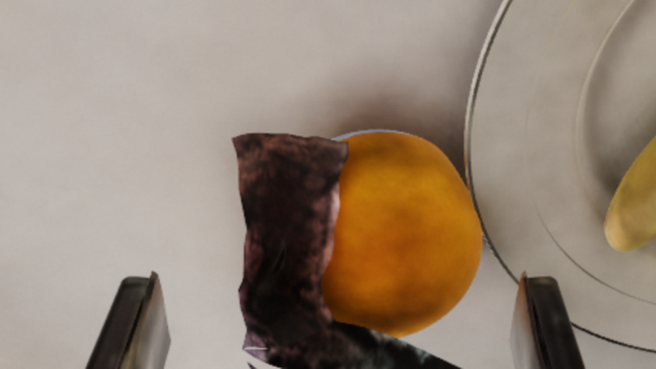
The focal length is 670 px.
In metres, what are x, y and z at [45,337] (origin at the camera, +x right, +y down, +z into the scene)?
(-0.094, 0.051, 0.229)

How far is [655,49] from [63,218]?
0.536 ft

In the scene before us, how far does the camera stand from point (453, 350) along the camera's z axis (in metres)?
0.222

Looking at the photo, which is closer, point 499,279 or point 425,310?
point 425,310

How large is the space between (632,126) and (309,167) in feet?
0.273

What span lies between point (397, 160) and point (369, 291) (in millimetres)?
29

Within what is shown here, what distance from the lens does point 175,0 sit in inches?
6.13

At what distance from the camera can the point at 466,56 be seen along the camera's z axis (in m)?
0.160

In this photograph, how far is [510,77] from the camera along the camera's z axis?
0.141 meters

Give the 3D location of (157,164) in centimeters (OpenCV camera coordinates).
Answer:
(-4.6, -0.5, 18.4)

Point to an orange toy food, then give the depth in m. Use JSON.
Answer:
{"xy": [394, 237], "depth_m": 0.141}

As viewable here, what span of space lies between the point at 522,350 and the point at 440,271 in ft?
0.083

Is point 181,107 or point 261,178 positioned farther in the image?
point 181,107

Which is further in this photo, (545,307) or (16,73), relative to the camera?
(16,73)

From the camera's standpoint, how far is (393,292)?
5.74 inches

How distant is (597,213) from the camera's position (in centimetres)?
17.0

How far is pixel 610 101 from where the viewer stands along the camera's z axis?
16.0 cm

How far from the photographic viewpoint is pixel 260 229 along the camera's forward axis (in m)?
0.151
